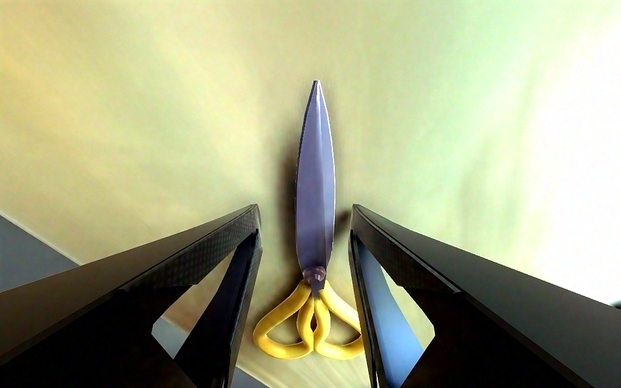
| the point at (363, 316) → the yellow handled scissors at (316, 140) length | 61 millimetres |
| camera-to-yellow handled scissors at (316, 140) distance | 63 millimetres |
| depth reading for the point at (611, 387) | 15 millimetres |
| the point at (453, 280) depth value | 28 millimetres |
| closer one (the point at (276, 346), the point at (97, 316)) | the point at (97, 316) |
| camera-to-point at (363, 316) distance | 62 millimetres |
